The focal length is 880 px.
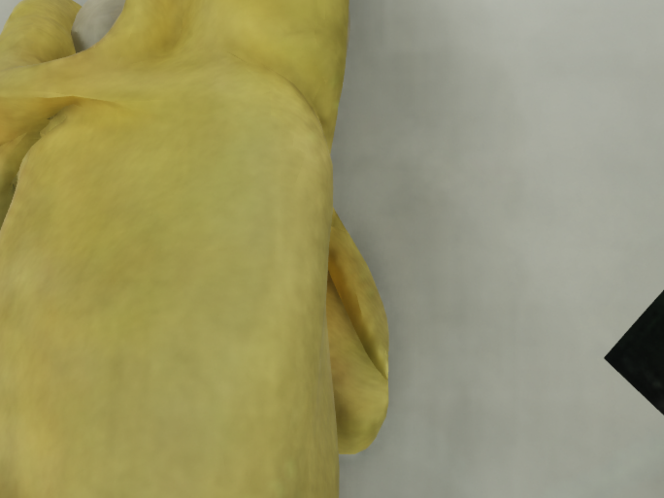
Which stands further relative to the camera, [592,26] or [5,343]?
[592,26]

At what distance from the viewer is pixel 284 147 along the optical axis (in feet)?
0.364

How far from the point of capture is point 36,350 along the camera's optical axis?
0.106 meters

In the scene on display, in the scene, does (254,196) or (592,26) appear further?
(592,26)

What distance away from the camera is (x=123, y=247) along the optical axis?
107 millimetres

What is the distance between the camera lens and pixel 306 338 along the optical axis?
105 mm

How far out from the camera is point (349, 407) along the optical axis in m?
0.127

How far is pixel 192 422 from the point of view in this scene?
9.8 centimetres

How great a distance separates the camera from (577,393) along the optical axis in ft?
0.566

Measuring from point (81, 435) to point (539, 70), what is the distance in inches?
4.88

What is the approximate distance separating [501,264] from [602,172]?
2.8 cm

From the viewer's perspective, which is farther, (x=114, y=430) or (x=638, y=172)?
(x=638, y=172)

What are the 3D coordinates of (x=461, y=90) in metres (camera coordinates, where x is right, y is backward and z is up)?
(0.026, -0.181, 0.032)

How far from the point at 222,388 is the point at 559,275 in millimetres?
97

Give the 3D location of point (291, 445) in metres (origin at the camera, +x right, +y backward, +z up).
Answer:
(-0.005, -0.102, -0.023)

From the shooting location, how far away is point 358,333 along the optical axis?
0.138 meters

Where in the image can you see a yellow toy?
(167, 108)
